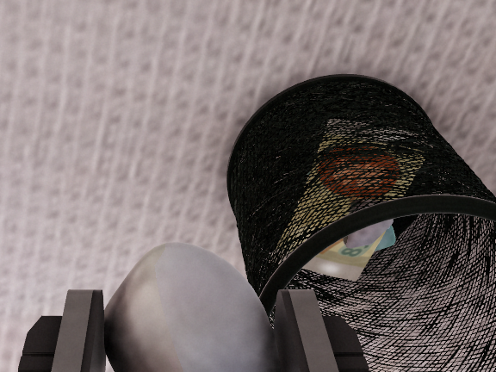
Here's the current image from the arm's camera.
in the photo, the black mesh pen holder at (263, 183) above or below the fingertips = Above.
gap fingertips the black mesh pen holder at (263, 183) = 100 millimetres.
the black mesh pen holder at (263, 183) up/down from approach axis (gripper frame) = Down 17 millimetres.
